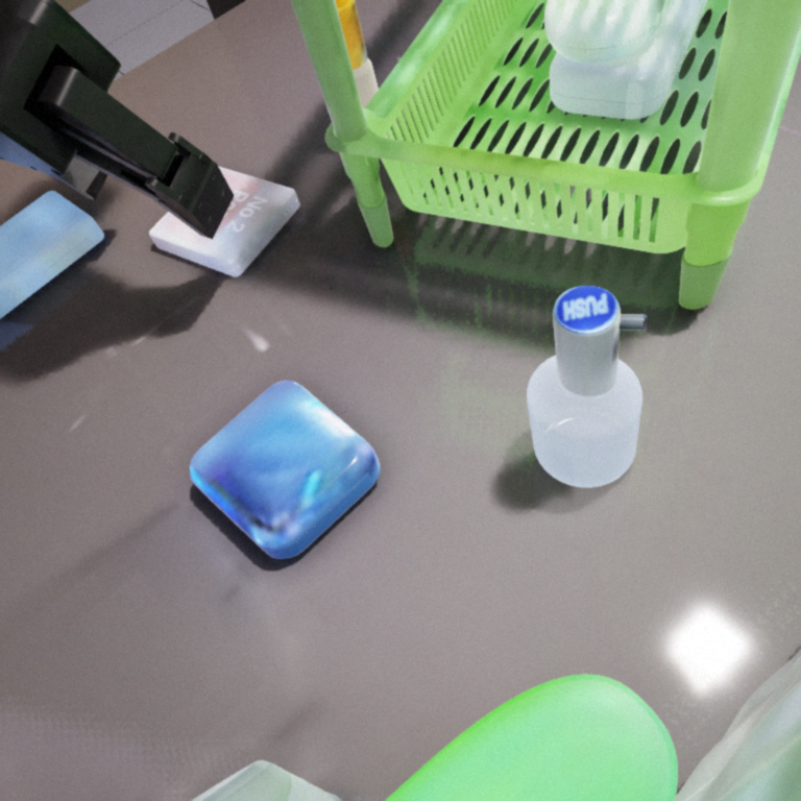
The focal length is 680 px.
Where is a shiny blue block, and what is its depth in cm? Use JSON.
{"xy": [308, 474], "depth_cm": 28.6}
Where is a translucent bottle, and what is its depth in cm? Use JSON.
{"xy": [589, 428], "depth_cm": 24.2}
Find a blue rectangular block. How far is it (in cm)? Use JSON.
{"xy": [64, 231], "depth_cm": 42.5}
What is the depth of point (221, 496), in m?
0.291
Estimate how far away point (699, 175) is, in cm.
26.1
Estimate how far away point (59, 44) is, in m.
0.263
